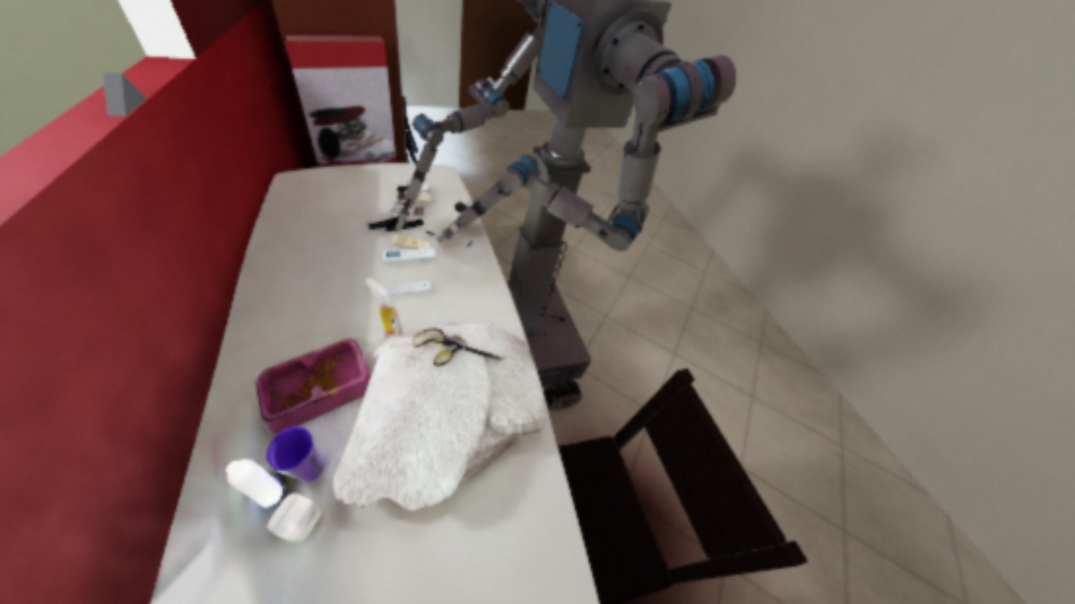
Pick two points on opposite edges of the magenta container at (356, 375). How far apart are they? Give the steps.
Real span ≈ 17.0 cm
Opposite edges: (300, 354), (324, 413)
Apparent span = sqrt((324 - 300)^2 + (413 - 354)^2) = 64 px
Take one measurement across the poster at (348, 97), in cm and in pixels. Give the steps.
Real span ≈ 39.1 cm
Opposite edges: (302, 102), (390, 94)
Apparent span = sqrt((390 - 302)^2 + (102 - 94)^2) = 88 px
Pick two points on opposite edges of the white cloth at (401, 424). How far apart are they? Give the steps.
Real span ≈ 29.0 cm
Opposite edges: (359, 410), (474, 449)
Apparent span = sqrt((474 - 359)^2 + (449 - 410)^2) = 121 px
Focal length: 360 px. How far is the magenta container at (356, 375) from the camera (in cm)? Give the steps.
Depth = focal length * real span / apparent span = 360 * 17.0 / 64 = 95.6 cm
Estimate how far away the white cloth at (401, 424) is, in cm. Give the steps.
Depth = focal length * real span / apparent span = 360 * 29.0 / 121 = 86.3 cm
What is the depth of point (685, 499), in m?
0.99
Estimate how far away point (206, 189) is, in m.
1.13
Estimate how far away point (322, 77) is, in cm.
158.9
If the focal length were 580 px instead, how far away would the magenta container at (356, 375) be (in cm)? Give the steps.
Depth = focal length * real span / apparent span = 580 * 17.0 / 64 = 154.1 cm
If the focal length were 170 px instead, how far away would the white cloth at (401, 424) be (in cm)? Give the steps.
Depth = focal length * real span / apparent span = 170 * 29.0 / 121 = 40.7 cm
